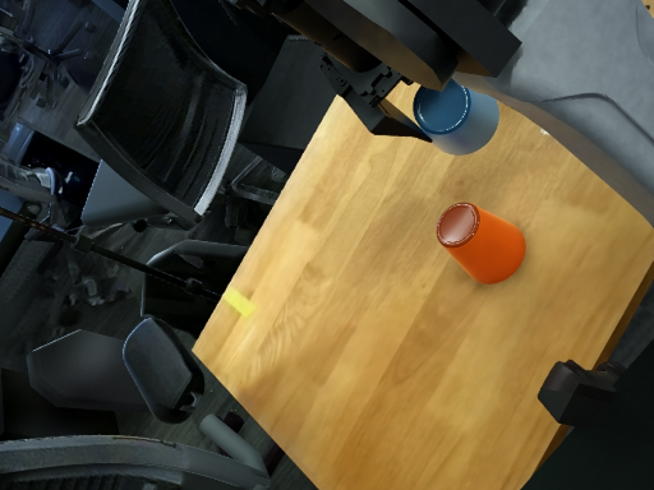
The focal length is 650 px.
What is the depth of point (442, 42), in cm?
22.3
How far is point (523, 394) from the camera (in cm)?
65.9
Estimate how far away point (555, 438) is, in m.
0.62
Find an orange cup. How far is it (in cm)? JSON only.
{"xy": [478, 237], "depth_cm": 67.6}
